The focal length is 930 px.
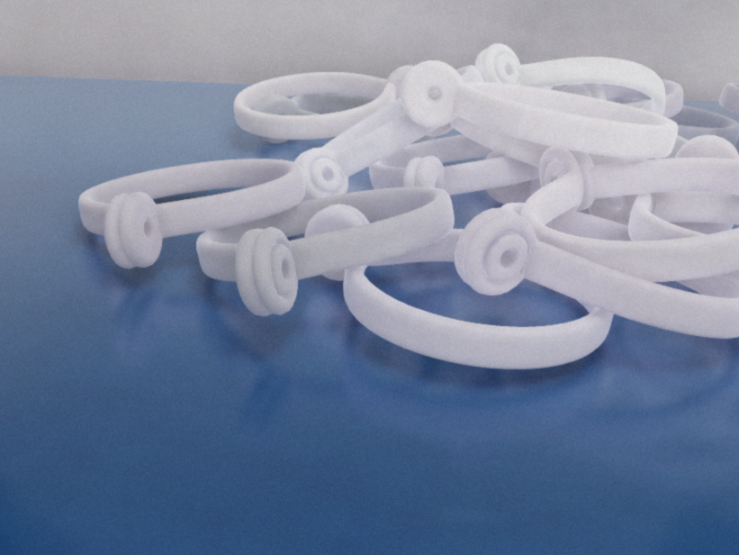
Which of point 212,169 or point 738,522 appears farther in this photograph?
point 212,169

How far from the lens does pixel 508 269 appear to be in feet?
0.46

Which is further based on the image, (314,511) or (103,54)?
(103,54)

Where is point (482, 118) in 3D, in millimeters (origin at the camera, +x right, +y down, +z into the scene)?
(21, -30, 175)

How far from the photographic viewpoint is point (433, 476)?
0.11 m

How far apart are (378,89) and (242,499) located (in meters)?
0.18

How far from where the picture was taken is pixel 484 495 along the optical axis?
0.11 meters

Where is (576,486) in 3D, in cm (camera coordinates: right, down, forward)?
(2.4, 2.4, 11.0)

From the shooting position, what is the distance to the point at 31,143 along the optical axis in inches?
9.60

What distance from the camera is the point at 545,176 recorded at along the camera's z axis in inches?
7.02

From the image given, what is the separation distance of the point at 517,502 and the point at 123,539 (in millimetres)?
44

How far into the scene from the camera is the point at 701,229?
0.19 m

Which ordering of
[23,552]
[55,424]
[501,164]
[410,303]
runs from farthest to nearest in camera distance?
[501,164] > [410,303] > [55,424] > [23,552]

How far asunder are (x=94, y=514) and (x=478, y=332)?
5.6cm

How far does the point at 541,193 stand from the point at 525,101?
1.91 inches

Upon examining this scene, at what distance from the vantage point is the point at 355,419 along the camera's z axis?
121 mm

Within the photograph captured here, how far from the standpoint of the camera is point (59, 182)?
21.2 cm
